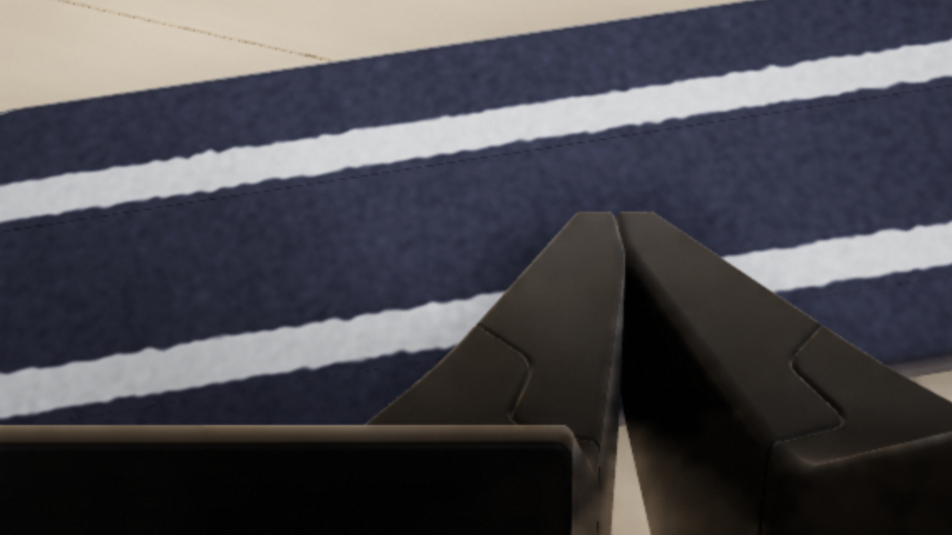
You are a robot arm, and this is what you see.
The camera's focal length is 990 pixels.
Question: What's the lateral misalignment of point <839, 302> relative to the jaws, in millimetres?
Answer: right 28 mm

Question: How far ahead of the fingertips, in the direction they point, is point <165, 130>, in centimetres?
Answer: 2.1 cm

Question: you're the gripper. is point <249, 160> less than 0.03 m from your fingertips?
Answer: no

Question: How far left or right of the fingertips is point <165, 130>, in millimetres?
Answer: left 56 mm

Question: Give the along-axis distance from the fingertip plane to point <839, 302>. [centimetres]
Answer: 0.5 cm

